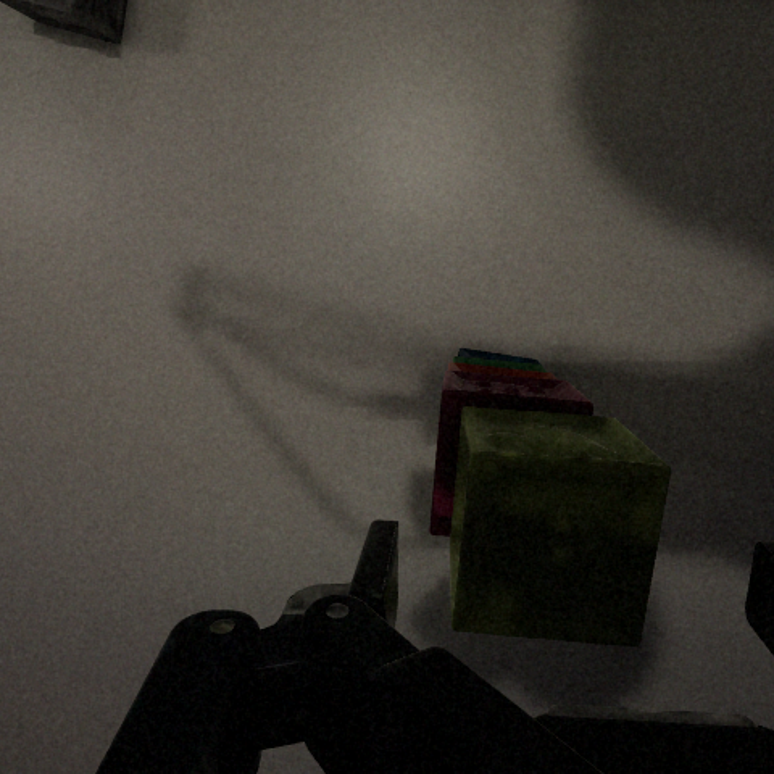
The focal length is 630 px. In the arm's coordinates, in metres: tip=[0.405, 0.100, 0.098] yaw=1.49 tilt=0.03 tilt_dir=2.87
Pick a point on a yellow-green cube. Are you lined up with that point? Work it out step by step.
Yellow-green cube: at (586, 491)
Spot straight below the gripper: (560, 529)
Gap right in the picture ≈ 0.006 m
Gap up in the picture ≈ 0.012 m
Picture right, in the arm's axes = (cos(yaw), sin(yaw)) = (cos(1.49), sin(1.49)) = (0.081, 0.997)
Picture up, in the arm's axes = (-sin(yaw), cos(yaw)) = (-0.997, 0.081)
Move = gap right * picture right + gap up * picture up = 0.006 * (0.081, 0.997) + 0.012 * (-0.997, 0.081) = (-0.011, 0.007) m
Goal = tip + move = (0.405, 0.100) + (-0.011, 0.007) = (0.394, 0.107) m
Length of the move = sqrt((-0.011)^2 + 0.007^2) = 0.013 m
Lined up (within 0.02 m)? 0.013 < 0.02, so yes
